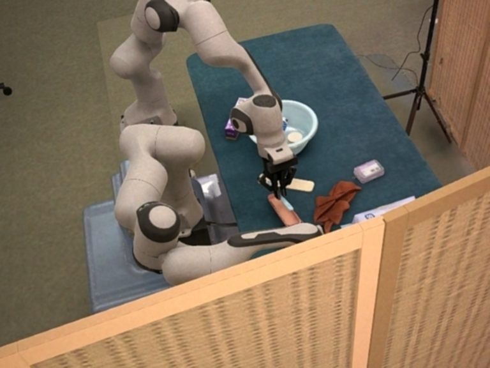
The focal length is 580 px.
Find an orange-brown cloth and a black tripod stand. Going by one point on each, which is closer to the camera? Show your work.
Orange-brown cloth: at (326, 213), depth ≈ 189.4 cm
Black tripod stand: at (418, 96), depth ≈ 306.0 cm
Comparison: 189.4 < 306.0
Closer to the camera: orange-brown cloth
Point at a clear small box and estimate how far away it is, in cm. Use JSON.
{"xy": [369, 168], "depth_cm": 199.5}
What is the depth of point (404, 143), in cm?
209.3
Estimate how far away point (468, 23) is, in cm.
275.2
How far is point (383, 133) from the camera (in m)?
2.136
